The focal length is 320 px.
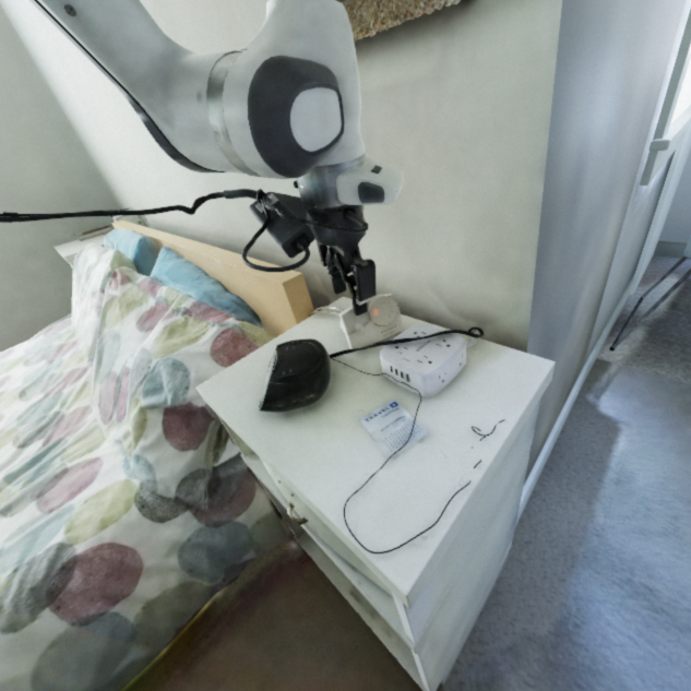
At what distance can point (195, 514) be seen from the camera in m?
0.748

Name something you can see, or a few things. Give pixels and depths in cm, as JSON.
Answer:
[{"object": "small wipe sachet", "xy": [386, 425], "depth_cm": 41.2}, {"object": "white power strip", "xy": [419, 373], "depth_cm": 42.2}]

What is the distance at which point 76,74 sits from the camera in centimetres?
142.0

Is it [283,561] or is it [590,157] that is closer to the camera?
[590,157]

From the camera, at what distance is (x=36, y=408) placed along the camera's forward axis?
1173 mm

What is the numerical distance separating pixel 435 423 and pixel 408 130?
42.1 centimetres

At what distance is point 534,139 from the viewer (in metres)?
0.346

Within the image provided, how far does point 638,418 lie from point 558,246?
973 mm

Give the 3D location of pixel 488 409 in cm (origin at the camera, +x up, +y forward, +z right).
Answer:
(-8.2, 40.0, 18.7)

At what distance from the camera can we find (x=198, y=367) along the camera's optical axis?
28.45 inches

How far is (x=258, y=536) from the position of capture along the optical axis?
785mm

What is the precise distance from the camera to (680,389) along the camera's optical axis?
107.5cm

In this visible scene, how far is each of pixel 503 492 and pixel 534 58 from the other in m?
0.566

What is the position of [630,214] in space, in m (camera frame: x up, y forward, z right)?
(0.395, 0.880, 0.862)

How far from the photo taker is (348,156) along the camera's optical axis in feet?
1.156

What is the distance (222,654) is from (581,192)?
126.7cm

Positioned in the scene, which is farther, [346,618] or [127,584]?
[346,618]

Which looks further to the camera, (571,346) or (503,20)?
(571,346)
